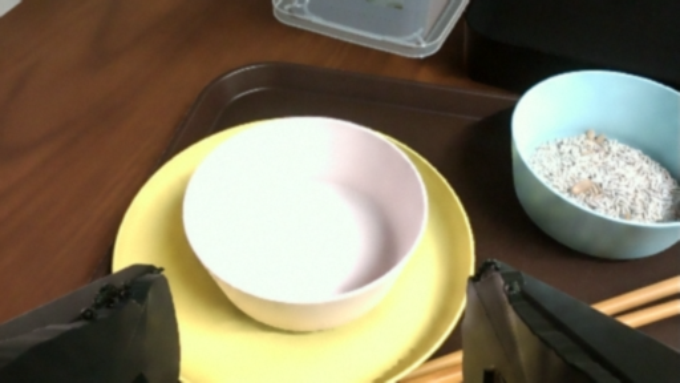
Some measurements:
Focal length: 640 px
Would you say the light blue bowl at (611, 109) is left or right of the gripper? Answer: For alignment with the light blue bowl at (611, 109), the direction of travel is right.
What distance separates the light blue bowl at (611, 109) from the camera? Round it. Answer: The camera is separated from the light blue bowl at (611, 109) by 40 cm.
Which direction, left or right, aligns the end effector with the spot at pixel (37, 297)? Answer: With the gripper as reference, the spot at pixel (37, 297) sits to the left.
With 18 cm more along my pointing direction, would I still be short of the clear plastic bin at (341, 32)? Answer: Yes.
Fingertips: closer than 20 cm to the spot at pixel (122, 178)? Answer: No.
I want to know the distance between the gripper fingertips and the spot at pixel (84, 234). Round it. Answer: Distance from the claw tips to the spot at pixel (84, 234) is estimated at 33 cm.
